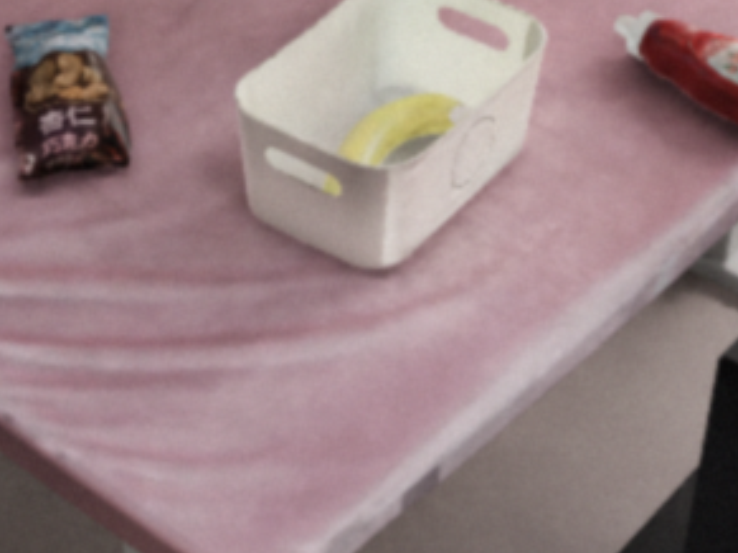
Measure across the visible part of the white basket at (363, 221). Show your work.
Actual size ≈ 26.4 cm
Edge pixels: (265, 222), (502, 2)
Size in pixels = √((502 − 265)² + (222 − 2)²) = 323 px
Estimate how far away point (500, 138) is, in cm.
180.4
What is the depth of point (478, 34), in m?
1.991
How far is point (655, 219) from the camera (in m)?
1.810
